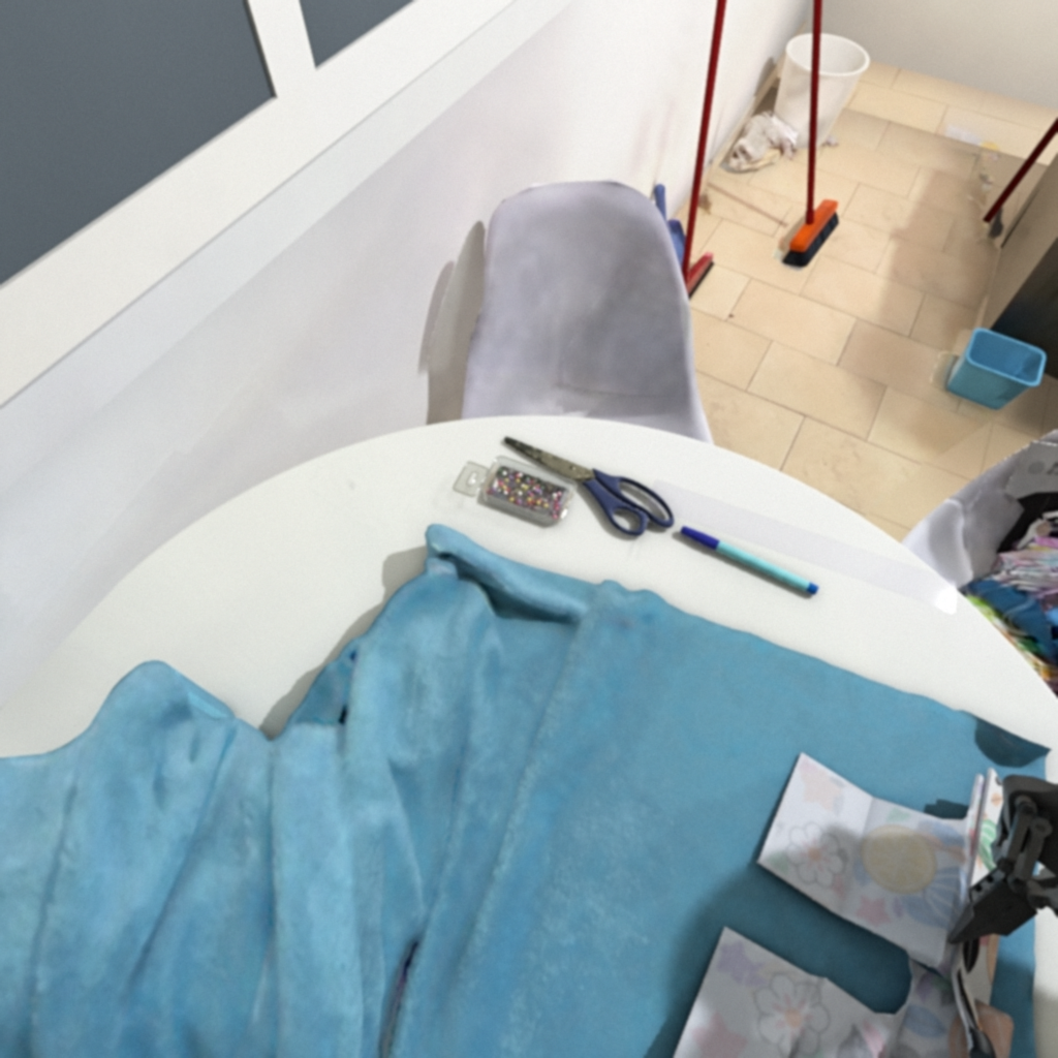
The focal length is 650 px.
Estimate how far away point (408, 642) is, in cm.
54.8
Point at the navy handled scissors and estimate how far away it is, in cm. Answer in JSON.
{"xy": [608, 487], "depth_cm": 67.1}
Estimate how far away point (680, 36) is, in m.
1.378
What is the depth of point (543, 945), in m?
0.473
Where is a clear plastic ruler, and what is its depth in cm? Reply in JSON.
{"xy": [900, 579], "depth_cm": 63.8}
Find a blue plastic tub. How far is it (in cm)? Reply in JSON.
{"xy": [983, 373], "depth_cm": 168.2}
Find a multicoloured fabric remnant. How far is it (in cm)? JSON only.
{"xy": [1041, 537], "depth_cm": 96.4}
